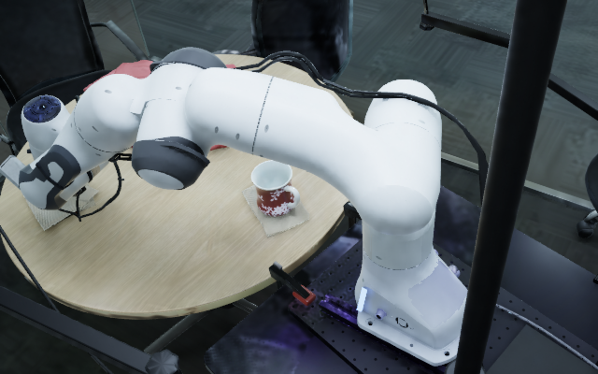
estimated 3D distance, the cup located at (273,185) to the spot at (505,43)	1.9 feet
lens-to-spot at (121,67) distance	6.0 feet
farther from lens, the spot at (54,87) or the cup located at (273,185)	the spot at (54,87)
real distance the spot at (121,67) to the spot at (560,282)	4.4 feet
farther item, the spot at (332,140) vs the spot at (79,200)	the spot at (79,200)
